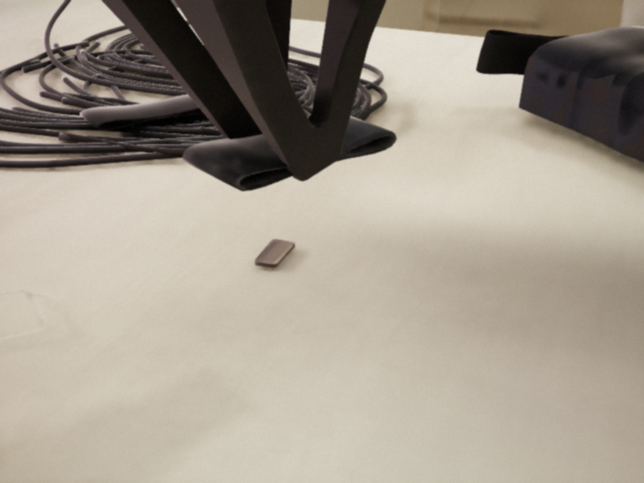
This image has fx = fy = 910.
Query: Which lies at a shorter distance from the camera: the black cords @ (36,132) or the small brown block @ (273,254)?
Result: small brown block
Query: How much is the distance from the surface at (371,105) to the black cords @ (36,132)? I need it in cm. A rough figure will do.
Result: 17
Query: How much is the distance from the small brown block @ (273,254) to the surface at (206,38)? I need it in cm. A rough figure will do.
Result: 14
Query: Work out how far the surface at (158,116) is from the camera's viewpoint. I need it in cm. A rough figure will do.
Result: 44
